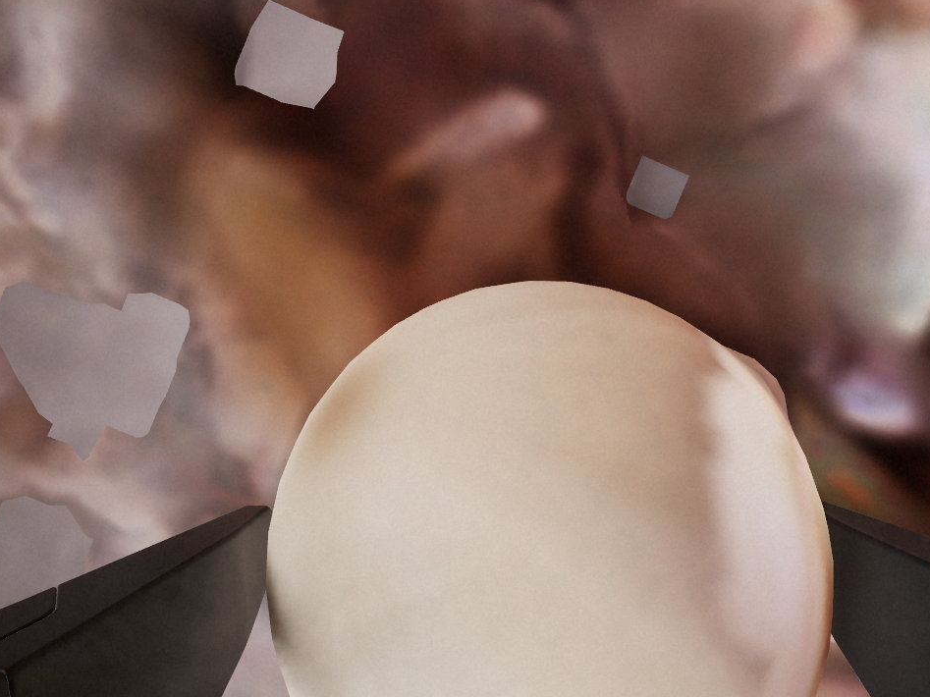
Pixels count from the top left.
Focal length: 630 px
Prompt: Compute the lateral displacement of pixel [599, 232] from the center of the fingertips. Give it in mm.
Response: right 15 mm

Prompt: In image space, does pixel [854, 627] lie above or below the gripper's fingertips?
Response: below

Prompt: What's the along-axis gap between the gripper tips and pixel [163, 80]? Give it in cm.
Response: 4.0 cm

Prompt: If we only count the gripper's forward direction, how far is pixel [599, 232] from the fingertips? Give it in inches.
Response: 1.3 in

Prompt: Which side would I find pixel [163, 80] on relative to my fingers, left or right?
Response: left

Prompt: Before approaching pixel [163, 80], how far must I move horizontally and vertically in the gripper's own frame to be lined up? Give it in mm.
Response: left 75 mm, up 80 mm

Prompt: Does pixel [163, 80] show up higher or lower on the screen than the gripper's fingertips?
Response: higher

